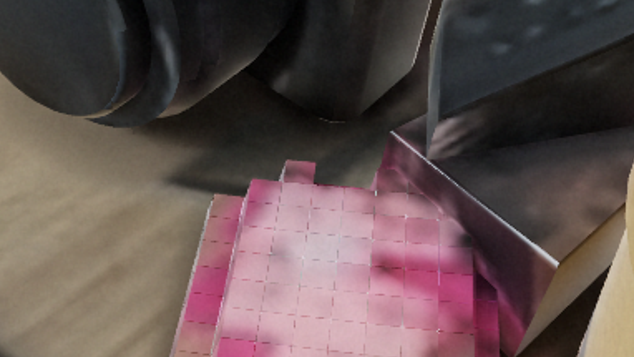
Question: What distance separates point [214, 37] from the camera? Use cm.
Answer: 16.1

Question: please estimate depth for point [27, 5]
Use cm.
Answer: 16.6

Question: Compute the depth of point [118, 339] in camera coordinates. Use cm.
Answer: 15.6

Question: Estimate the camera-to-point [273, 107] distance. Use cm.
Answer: 20.6

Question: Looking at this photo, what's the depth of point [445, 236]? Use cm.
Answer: 15.7

